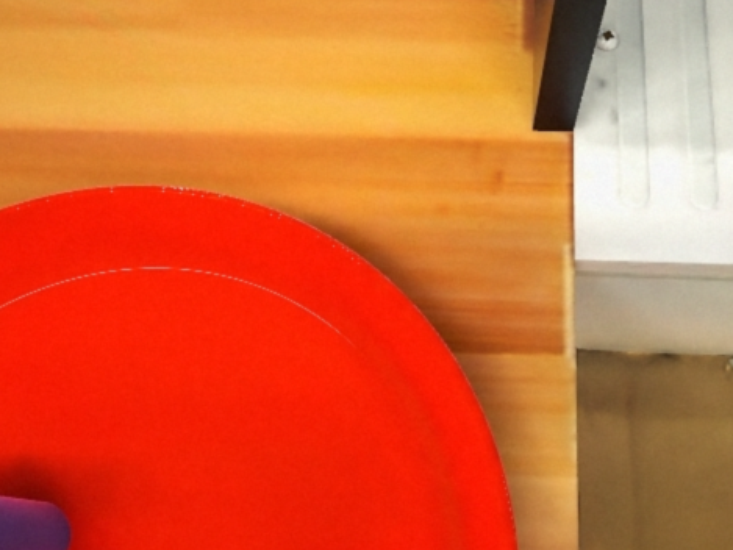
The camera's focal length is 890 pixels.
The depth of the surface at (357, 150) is 24.5 centimeters.
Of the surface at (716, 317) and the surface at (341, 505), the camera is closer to the surface at (341, 505).
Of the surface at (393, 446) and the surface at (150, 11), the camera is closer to the surface at (393, 446).
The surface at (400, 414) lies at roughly 21.9 centimeters from the camera.
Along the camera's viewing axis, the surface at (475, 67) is 24.9 centimeters out.
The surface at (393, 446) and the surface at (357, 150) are 8.1 centimeters apart.
